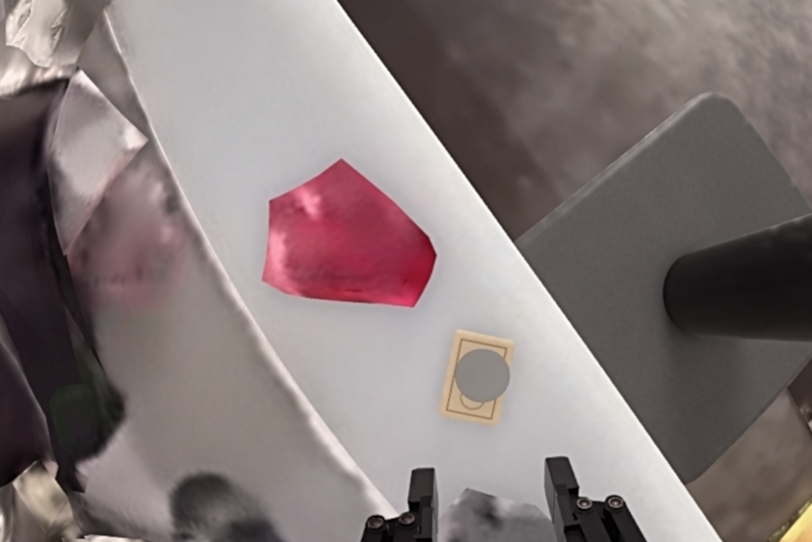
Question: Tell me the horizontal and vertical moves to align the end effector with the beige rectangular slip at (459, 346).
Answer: 10 millimetres left; 33 millimetres up

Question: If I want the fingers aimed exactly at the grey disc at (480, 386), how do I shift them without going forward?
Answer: 2 millimetres left; 18 millimetres up

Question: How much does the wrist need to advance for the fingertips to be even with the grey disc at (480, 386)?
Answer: 39 millimetres

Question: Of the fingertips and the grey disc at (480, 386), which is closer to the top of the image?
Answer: the grey disc at (480, 386)

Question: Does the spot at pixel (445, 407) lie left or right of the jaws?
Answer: left

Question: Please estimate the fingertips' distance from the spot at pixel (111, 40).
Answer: 314 millimetres

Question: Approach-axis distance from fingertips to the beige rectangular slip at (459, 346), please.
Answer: 47 millimetres

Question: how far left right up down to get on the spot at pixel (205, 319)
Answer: 129 millimetres left; 39 millimetres up

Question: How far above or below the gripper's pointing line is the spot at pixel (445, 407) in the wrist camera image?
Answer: 9 millimetres up

